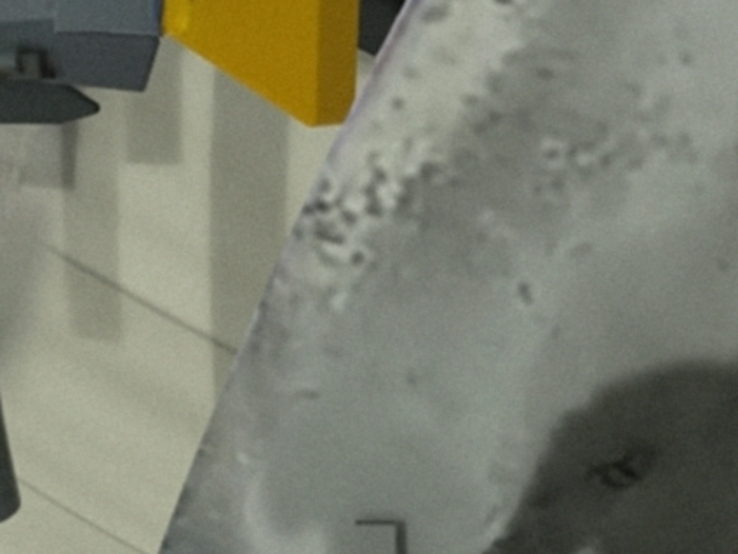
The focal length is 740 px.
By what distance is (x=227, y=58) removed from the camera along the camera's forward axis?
0.655ft

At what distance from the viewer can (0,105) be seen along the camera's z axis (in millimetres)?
218

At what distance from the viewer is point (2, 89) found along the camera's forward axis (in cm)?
21.6

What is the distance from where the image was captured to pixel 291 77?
20.6 centimetres

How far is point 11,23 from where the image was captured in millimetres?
199

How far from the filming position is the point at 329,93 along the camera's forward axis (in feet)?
0.712

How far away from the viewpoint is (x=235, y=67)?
0.201 m
